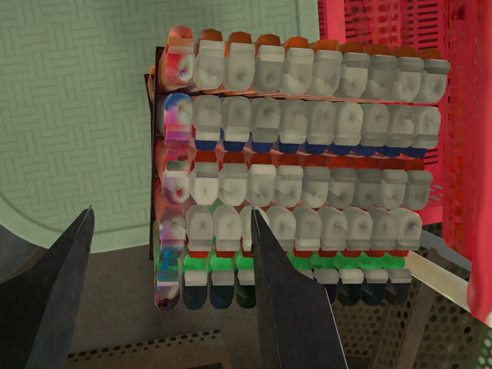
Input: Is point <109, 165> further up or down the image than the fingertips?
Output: Up
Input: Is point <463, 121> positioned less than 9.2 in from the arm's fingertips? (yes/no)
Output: No
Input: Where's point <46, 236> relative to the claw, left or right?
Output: Left
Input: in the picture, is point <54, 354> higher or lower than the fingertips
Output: Lower
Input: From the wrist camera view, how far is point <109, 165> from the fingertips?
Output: Approx. 11.8 in
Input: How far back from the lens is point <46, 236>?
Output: Approx. 16.2 in
